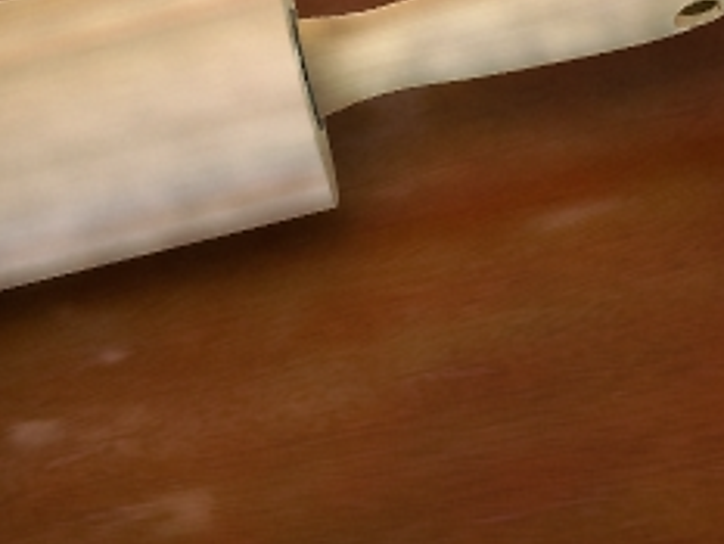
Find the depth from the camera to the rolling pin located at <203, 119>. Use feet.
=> 4.2
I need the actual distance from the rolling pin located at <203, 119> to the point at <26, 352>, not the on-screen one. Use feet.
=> 0.2
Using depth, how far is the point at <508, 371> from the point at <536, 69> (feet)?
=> 0.3
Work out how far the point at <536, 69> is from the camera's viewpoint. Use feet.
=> 4.4
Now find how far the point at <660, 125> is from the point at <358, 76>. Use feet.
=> 0.2
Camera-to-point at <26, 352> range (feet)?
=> 4.3
